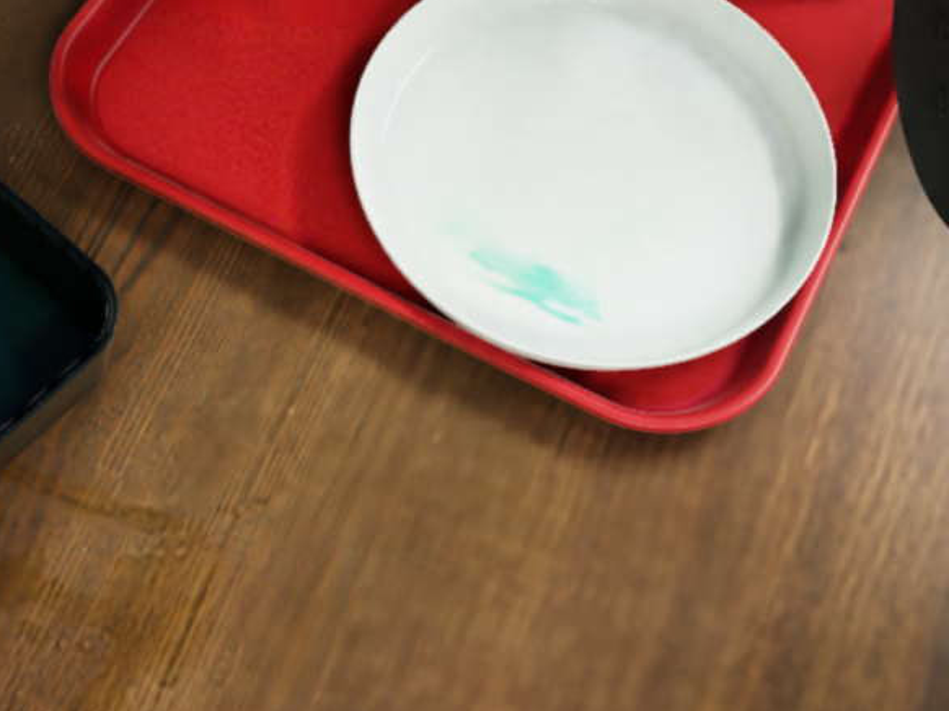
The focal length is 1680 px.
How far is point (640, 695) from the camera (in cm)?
55.4
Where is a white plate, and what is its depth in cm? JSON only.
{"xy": [537, 211], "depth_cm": 63.9}
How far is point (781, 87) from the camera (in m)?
0.660
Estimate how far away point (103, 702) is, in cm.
54.7
